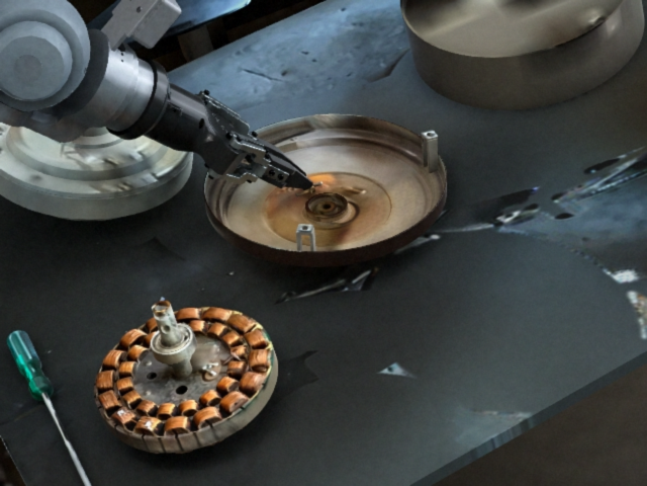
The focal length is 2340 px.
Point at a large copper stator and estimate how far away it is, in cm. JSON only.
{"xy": [157, 382], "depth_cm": 184.2}
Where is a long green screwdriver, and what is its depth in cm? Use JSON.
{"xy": [44, 387], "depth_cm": 190.8}
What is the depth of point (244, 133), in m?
1.987
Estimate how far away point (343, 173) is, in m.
2.045
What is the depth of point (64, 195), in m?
1.998
